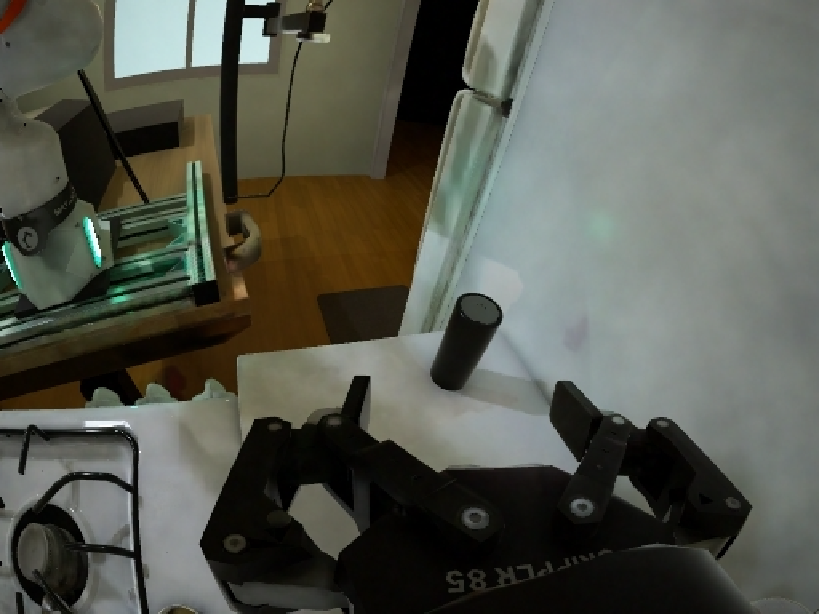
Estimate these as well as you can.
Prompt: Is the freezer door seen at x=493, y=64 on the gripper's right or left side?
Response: Right.

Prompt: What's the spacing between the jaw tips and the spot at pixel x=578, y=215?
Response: 0.200 metres.

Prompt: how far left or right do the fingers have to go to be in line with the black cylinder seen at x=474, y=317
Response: Right by 0.026 metres.

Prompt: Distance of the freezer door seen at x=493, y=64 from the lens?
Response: 0.317 metres.

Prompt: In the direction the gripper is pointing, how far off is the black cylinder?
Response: 0.105 metres.

